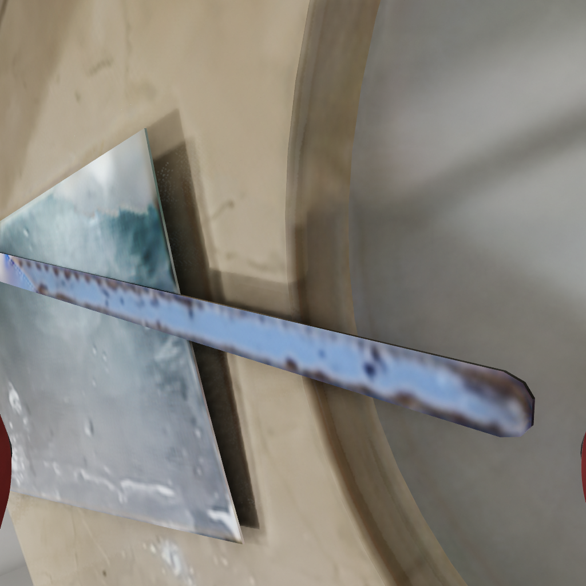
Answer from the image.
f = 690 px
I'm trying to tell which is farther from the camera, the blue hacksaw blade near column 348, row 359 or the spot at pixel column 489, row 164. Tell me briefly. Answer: I think the spot at pixel column 489, row 164.
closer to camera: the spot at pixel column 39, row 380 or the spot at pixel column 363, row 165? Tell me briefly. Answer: The spot at pixel column 363, row 165, by the look of it.
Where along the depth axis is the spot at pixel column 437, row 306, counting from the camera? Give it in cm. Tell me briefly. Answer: Estimated at 21.4 cm.
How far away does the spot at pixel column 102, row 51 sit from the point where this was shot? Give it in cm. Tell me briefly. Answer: 23.9 cm or so.
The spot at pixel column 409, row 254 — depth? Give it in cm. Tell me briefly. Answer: 20.9 cm or so.
